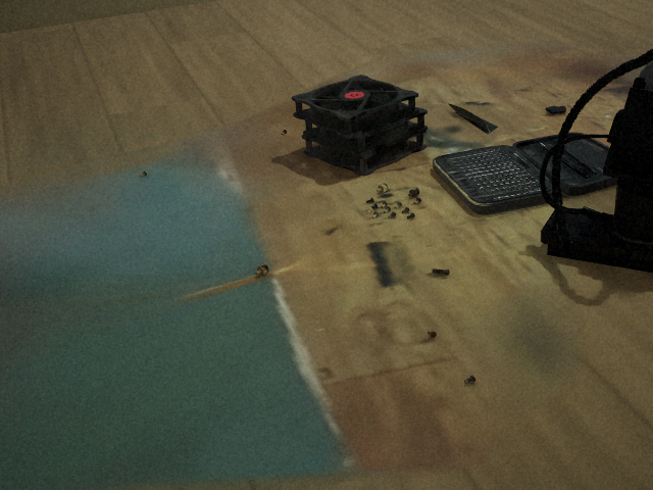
Q: From the camera, how far is the black fan @ [368, 111]?
A: 1184 mm
Q: I need to know: is the point at [101, 3] over 1500 mm from the camera? Return a boolean.
A: true
Q: I'd like to know the distance between the black fan @ [368, 111] and the point at [575, 253].
A: 337 mm
Q: How far into the scene is the point at [571, 222], counting from the camera?
A: 1006 mm
Q: How far apart are the point at [465, 172] and the point at [594, 145] in real space, point to point?
A: 187 mm
Q: Tell me the distance from the camera to the point at [630, 157].
A: 946 mm
Q: Say which is nearer to the lens: the point at [575, 253] or the point at [465, 172].
A: the point at [575, 253]
Q: Less than 2100 mm from the camera: is that where the point at [626, 196] is? Return a boolean.
A: true
